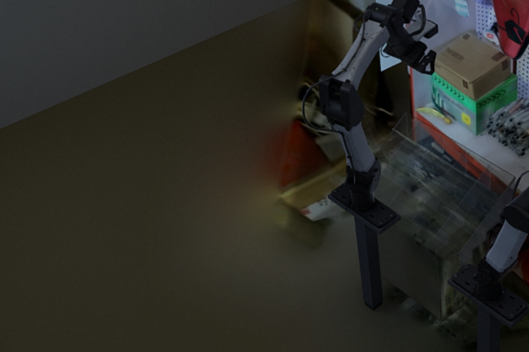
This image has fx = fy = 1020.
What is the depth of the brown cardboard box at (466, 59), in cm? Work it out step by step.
True size ≈ 20.1 cm
Edge pixels: (447, 45), (500, 85)
Size in the image = √((500 - 447)² + (85 - 45)²) = 66 px
Distance = focal length × true size / size in the image = 1020 × 20.1 / 66 = 310.6 cm
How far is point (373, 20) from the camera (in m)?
2.515
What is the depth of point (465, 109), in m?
2.974
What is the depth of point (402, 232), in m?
2.911
